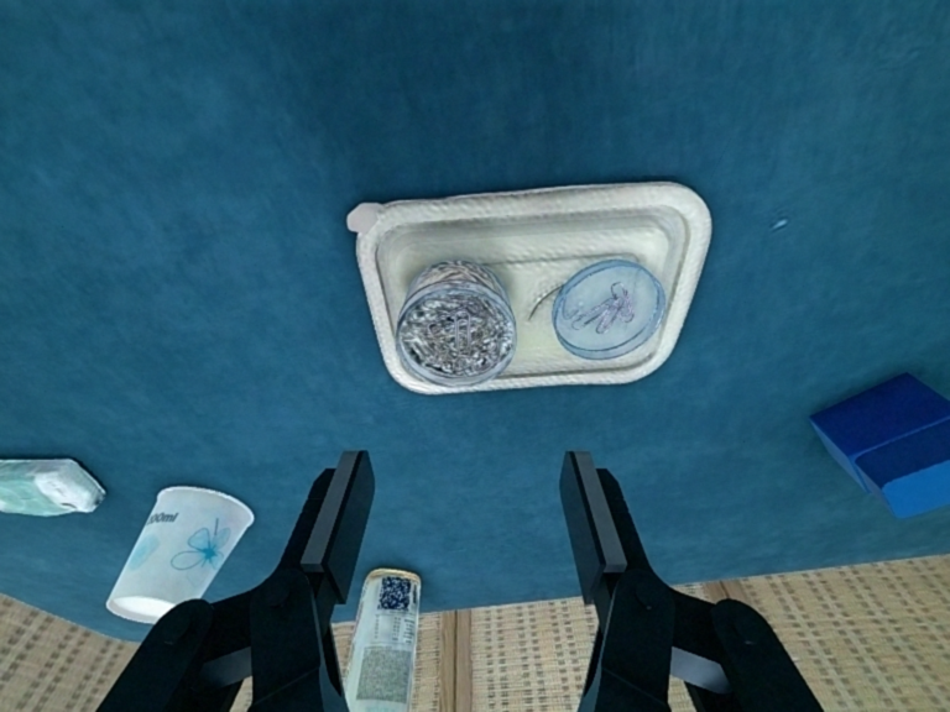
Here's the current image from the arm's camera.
The distance between the lens and the clear round lid at pixel <586, 286> is 20.5 cm.
To fit around the round container at pixel <473, 272>, the fingers should spread 5.6 cm.
